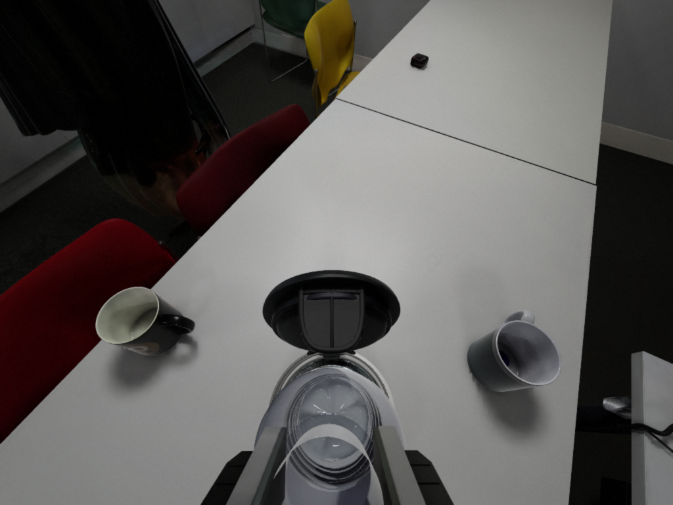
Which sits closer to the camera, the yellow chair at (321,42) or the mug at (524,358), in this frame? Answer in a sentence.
Depth-wise, of the yellow chair at (321,42) and the mug at (524,358), the nearer is the mug.

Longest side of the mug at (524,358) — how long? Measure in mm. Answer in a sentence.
The span of the mug at (524,358) along its longest direction is 125 millimetres.

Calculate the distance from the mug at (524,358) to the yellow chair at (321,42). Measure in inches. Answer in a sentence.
The distance separating the mug at (524,358) and the yellow chair at (321,42) is roughly 54.3 inches.

